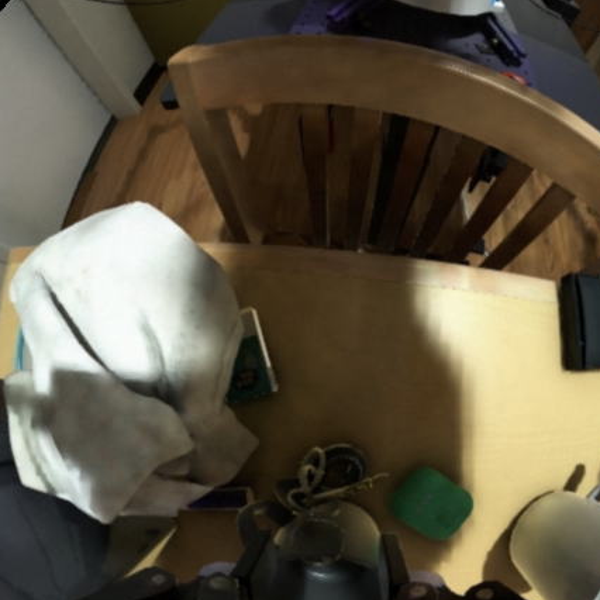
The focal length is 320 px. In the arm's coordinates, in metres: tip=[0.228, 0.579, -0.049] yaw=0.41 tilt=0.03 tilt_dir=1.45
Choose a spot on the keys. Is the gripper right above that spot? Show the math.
Keys: pixel (310, 475)
Going straight down, the gripper lands at: (330, 514)
Error right in the image: about -0.016 m
Error up in the image: about 0.006 m
Image right, in the arm's axes = (cos(yaw), sin(yaw)) = (cos(0.41), sin(0.41)) = (0.917, 0.399)
Image up, in the arm's axes = (-sin(yaw), cos(yaw)) = (-0.399, 0.917)
Move = error right * image right + error up * image up = -0.016 * (0.917, 0.399) + 0.006 * (-0.399, 0.917) = (-0.017, -0.001) m
New position = tip + move = (0.228, 0.579) + (-0.017, -0.001) = (0.211, 0.578) m
Distance to move = sqrt((-0.017)^2 + (-0.001)^2) = 0.017 m
Lined up (within 0.02 m)? 0.017 < 0.02, so yes
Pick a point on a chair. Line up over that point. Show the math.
Chair: pixel (204, 82)
Going straight down, the gripper lands at: (330, 514)
Error right in the image: about -0.102 m
Error up in the image: about 0.293 m
Image right, in the arm's axes = (cos(yaw), sin(yaw)) = (cos(0.41), sin(0.41)) = (0.917, 0.399)
Image up, in the arm's axes = (-sin(yaw), cos(yaw)) = (-0.399, 0.917)
Move = error right * image right + error up * image up = -0.102 * (0.917, 0.399) + 0.293 * (-0.399, 0.917) = (-0.210, 0.228) m
New position = tip + move = (0.228, 0.579) + (-0.210, 0.228) = (0.018, 0.807) m
Distance to move = sqrt((-0.210)^2 + 0.228^2) = 0.310 m
Already lined up (within 0.02 m)? 0.310 >= 0.02, so no
